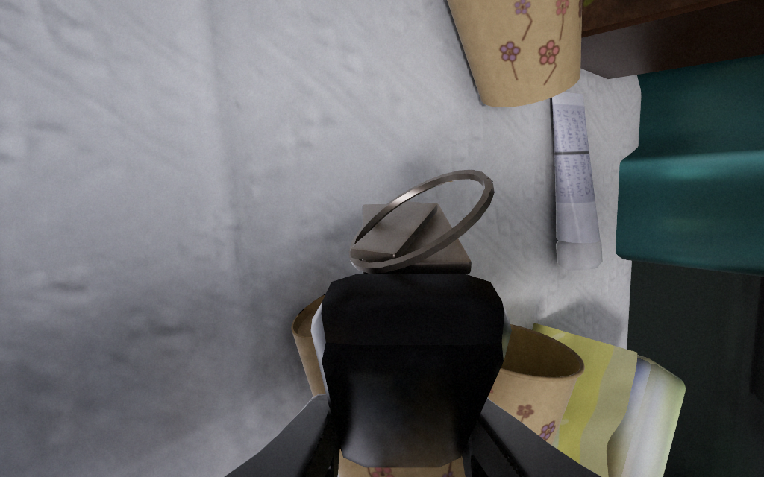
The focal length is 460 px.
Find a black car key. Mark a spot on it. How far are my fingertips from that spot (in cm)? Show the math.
Where the fingertips would meet: at (400, 415), depth ≈ 10.4 cm
Black car key: at (383, 352), depth ≈ 6.2 cm
Forward = object depth - fingertip depth = 6.2 - 10.4 = -4.2 cm
Right of the fingertips ≈ -0.4 cm
Down from the fingertips ≈ -2.5 cm
Total distance = sqrt(forward^2 + right^2 + down^2) = sqrt((-4.2)^2 + (-0.4)^2 + (-2.5)^2) = 4.9 cm
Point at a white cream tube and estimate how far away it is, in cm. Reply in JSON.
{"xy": [572, 191], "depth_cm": 30.0}
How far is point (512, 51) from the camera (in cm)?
20.9
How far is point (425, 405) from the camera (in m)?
0.072
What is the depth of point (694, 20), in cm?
22.8
